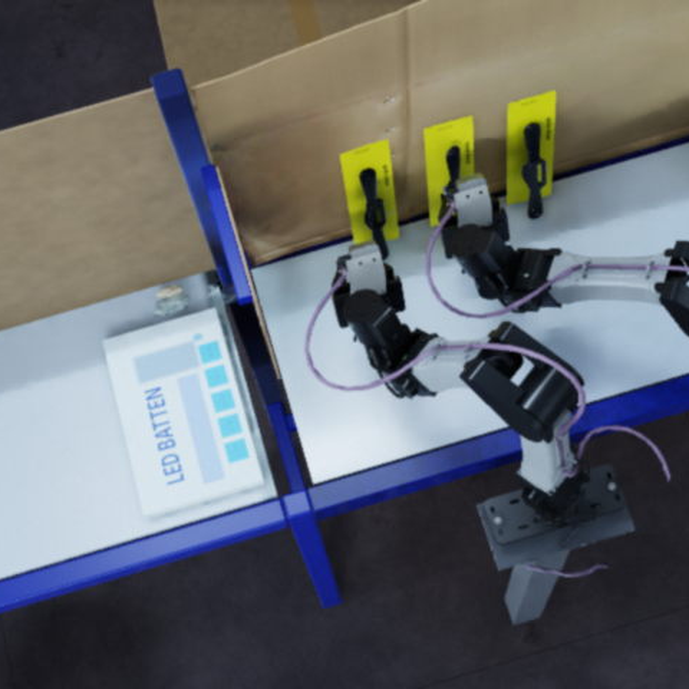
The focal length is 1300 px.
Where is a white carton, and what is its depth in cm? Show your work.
Position in the image: (170, 409)
Edges: (123, 428), (240, 396)
Size in the image = √((240 - 123)² + (428 - 396)²) = 121 px
Actual size ≈ 18.9 cm
Distance = focal length · actual size / size in the image = 1300 · 18.9 / 121 = 203.1 cm
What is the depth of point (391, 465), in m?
2.00
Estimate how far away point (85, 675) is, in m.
2.65
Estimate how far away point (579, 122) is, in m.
2.05
